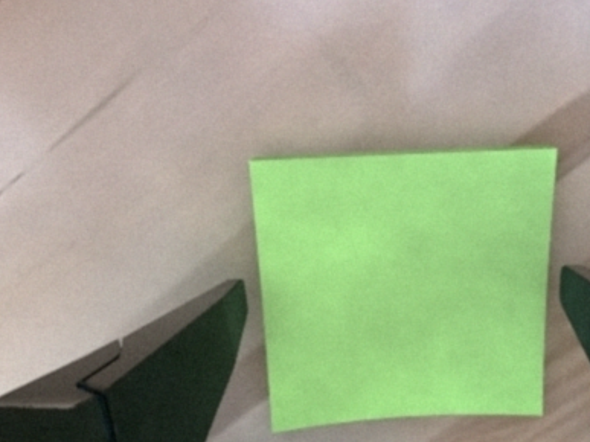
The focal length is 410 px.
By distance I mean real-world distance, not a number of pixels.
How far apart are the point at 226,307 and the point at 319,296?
0.025 meters

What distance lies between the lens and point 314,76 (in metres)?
0.098

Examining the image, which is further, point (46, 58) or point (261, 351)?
point (261, 351)

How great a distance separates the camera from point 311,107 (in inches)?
3.97

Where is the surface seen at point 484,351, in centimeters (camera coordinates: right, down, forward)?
(5.2, 3.5, 11.2)

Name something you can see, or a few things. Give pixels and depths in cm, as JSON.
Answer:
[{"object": "green sticky notes", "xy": [455, 229], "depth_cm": 10.1}]

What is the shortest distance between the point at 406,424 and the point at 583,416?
0.054m

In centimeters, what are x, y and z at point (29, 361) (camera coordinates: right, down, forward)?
(-7.3, 3.9, 13.8)

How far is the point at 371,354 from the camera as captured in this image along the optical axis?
11.6cm

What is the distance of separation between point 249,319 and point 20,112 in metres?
0.078

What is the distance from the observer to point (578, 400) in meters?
0.121

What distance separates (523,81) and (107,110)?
0.339 feet

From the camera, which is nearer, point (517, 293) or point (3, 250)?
point (517, 293)

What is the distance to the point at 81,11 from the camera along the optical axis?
100mm

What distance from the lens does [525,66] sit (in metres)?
0.090

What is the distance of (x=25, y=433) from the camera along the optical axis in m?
0.055

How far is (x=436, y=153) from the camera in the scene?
0.312 feet
